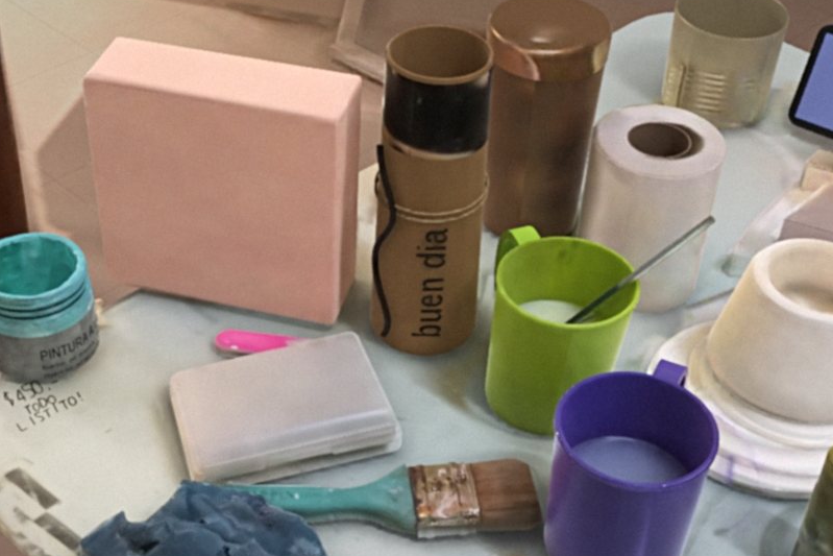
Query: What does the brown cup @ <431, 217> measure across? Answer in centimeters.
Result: 6.8 centimeters.
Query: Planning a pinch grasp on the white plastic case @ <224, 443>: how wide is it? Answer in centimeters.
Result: 12.4 centimeters.
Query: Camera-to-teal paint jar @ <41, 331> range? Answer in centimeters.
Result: 84.9 centimeters.
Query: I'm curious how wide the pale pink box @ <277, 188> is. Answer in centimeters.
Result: 16.9 centimeters.
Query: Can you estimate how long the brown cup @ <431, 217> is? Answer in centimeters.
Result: 20.8 centimeters.
